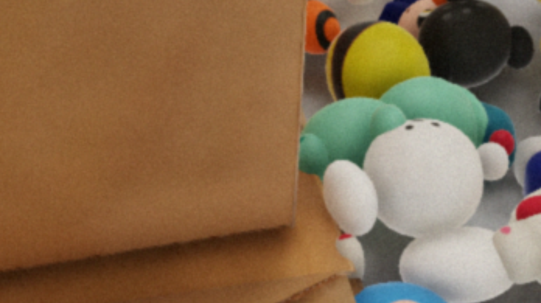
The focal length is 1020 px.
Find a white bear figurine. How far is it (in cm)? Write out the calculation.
Pixel: (462, 266)
Opposite edges: (417, 119), (486, 299)
Apparent span = sqrt((486 - 417)**2 + (299 - 119)**2) = 193 px
Real span ~ 4.9 cm
Depth = focal length * real span / apparent span = 1020 * 4.9 / 193 = 25.9 cm
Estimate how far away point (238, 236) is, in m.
0.263
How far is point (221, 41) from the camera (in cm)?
22.2
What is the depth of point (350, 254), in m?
0.257
